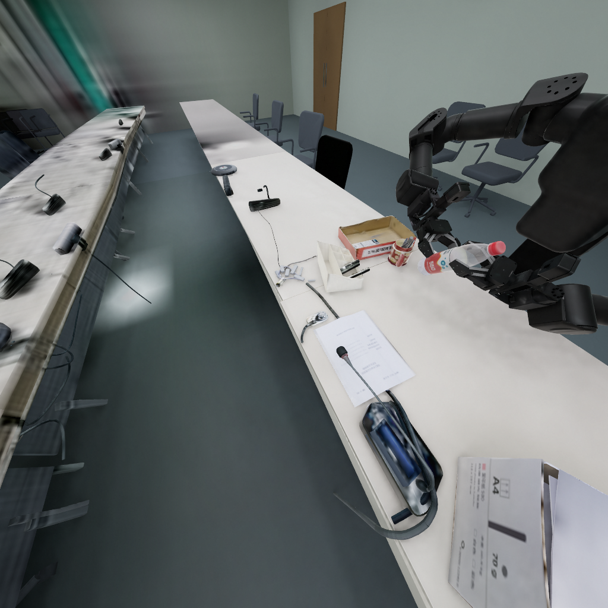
Give me the depth of the clear water bottle at [464, 255]. Use millimeters. Leave out the unit.
Answer:
518
Give me the depth of the spot at pixel [500, 257]. Use millimeters. Leave out the unit.
Answer:
510
Give me the depth of the spot at pixel [432, 498]. Use millimeters. Leave out the unit.
Answer:
401
Give me the depth of the spot at pixel [581, 551]. Use millimeters. Leave out the unit.
Answer:
261
Give me the depth of the spot at pixel [563, 178]. Use millimeters. Leave out the unit.
Answer:
551
Give me the depth of the beige open box at [329, 255]. Use millimeters. Leave out the unit.
Answer:
927
Which is the more faraway one, the spot at pixel [458, 550] or the red mug at [397, 252]?
Answer:
red mug at [397, 252]
How far away does the spot at pixel [544, 82] sit from the point where this was shot? Use millimeters. Leave out the unit.
Answer:
541
